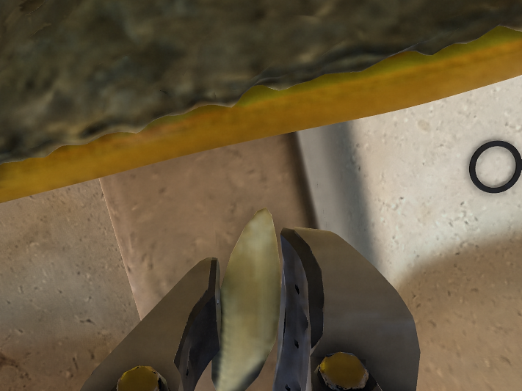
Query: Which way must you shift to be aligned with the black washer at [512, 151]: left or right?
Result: The answer is right.
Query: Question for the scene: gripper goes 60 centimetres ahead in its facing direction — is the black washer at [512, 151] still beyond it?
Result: no
